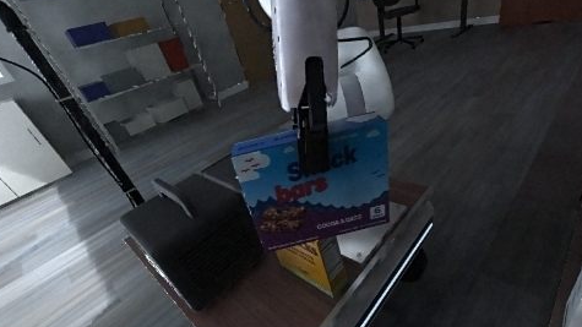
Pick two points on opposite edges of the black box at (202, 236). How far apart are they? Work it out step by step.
Actual span ≈ 27.3 cm
Edge pixels: (151, 180), (238, 276)
Span in the image = √((238 - 151)² + (276 - 180)²) = 130 px
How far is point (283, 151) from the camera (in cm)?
28.8
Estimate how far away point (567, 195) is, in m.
1.142
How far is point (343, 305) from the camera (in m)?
0.516
